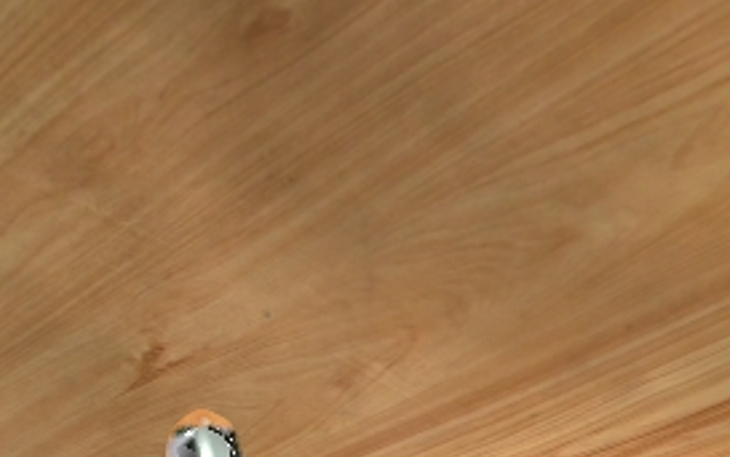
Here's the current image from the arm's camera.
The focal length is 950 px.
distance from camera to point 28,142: 191 mm
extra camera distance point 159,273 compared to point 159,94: 39 mm
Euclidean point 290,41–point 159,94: 28 mm
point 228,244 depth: 219 mm
